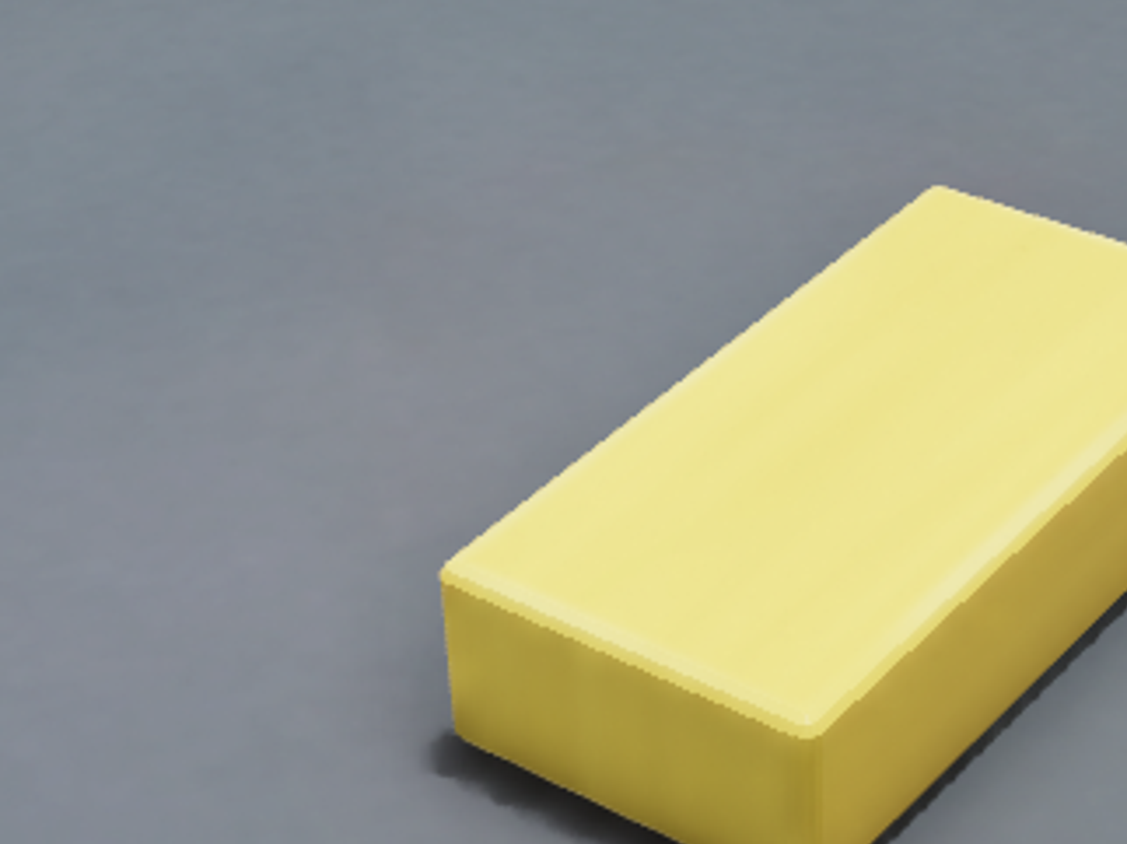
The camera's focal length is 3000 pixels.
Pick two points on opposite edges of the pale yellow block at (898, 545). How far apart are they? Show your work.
Real size ≈ 3.3 cm
Endpoints: (714, 357), (1032, 682)
Size in pixels = sqrt((1032 - 714)^2 + (682 - 357)^2) = 455 px
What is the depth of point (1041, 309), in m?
0.22
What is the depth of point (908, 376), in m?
0.21
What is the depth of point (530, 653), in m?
0.20
